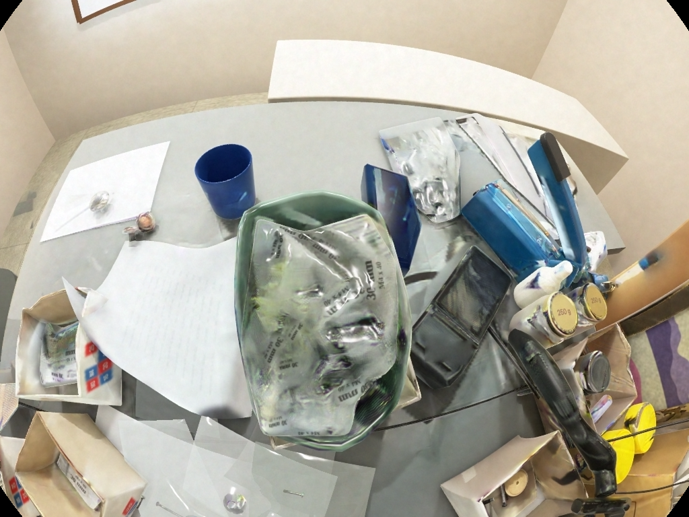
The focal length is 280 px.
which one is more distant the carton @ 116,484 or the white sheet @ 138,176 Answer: the white sheet
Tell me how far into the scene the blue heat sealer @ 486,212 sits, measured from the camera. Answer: 41.2 centimetres
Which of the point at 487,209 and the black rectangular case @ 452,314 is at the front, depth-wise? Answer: the black rectangular case @ 452,314
